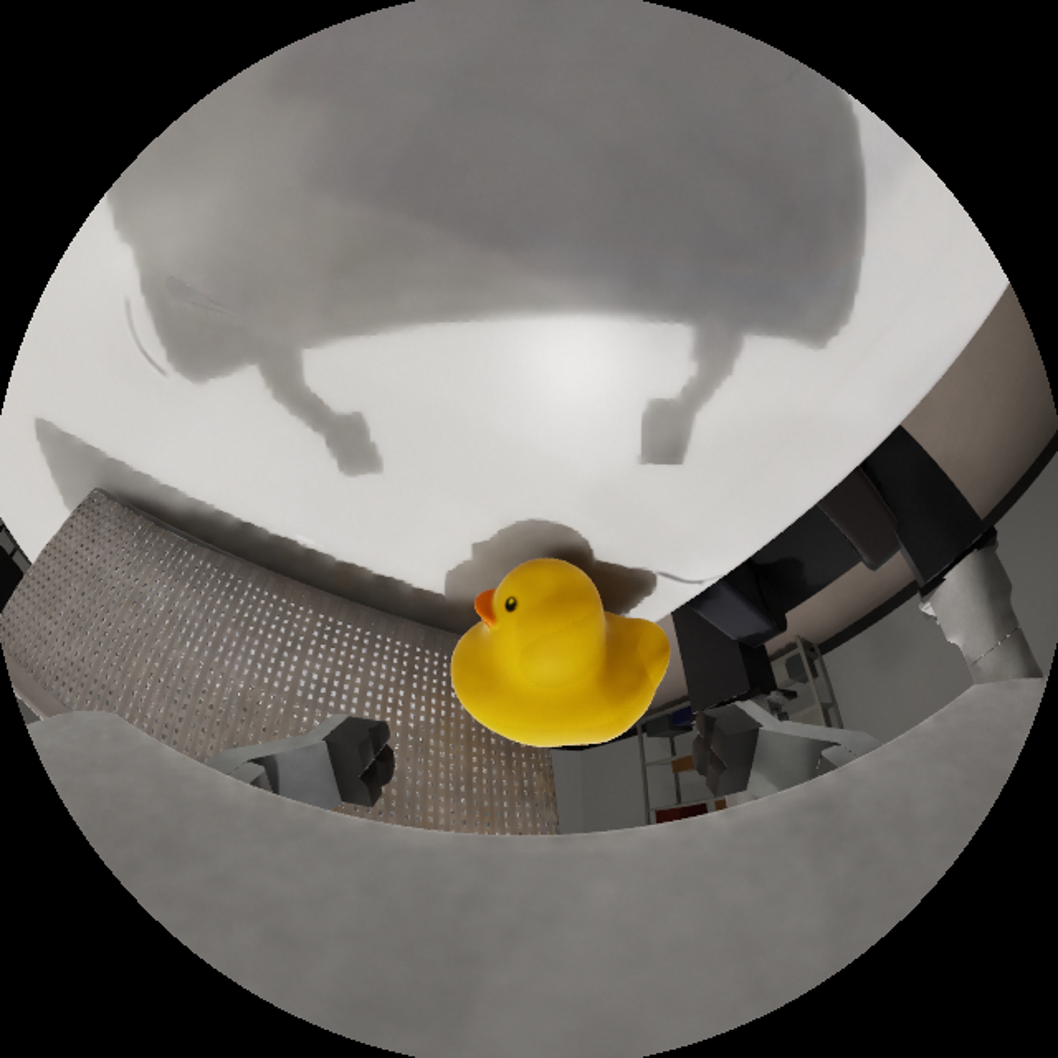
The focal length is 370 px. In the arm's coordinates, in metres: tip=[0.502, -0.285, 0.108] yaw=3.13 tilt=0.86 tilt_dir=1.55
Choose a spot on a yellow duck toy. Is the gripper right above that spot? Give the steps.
Yellow duck toy: at (607, 676)
Spot straight below the gripper: (539, 526)
Error right in the picture ~ 0.023 m
Error up in the picture ~ -0.035 m
Picture right, in the arm's axes = (cos(yaw), sin(yaw)) = (cos(3.13), sin(3.13)) = (-1.000, 0.012)
Picture up, in the arm's axes = (-sin(yaw), cos(yaw)) = (-0.012, -1.000)
Move = error right * picture right + error up * picture up = 0.023 * (-1.000, 0.012) + (-0.035) * (-0.012, -1.000) = (-0.023, 0.035) m
Goal = tip + move = (0.502, -0.285) + (-0.023, 0.035) = (0.479, -0.250) m
Length of the move = sqrt((-0.023)**2 + 0.035**2) = 0.042 m
Lined up (within 0.02 m)? 0.042 >= 0.02, so no
